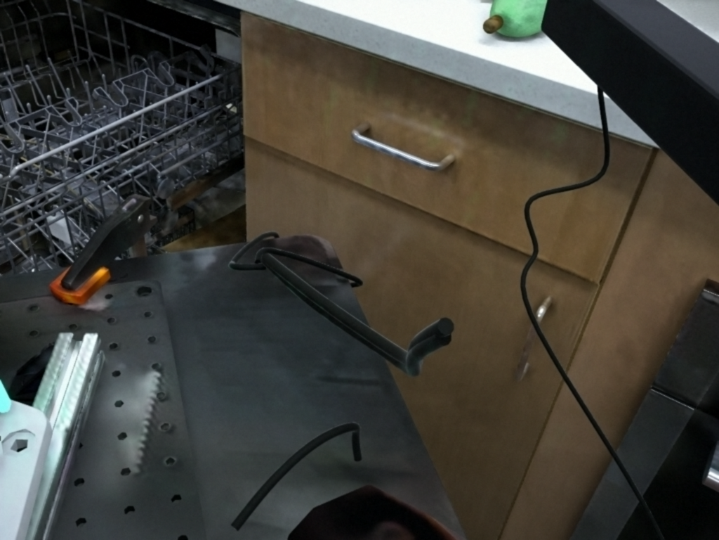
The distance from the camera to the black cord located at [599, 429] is fifty-one centimetres.
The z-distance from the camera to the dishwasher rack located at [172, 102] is eighty-five centimetres.
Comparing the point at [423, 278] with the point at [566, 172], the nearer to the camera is the point at [566, 172].
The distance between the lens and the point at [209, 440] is forty-three centimetres.
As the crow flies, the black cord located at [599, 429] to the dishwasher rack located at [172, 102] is sixty-three centimetres.
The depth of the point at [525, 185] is sixty-six centimetres.
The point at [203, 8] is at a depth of eighty-five centimetres.
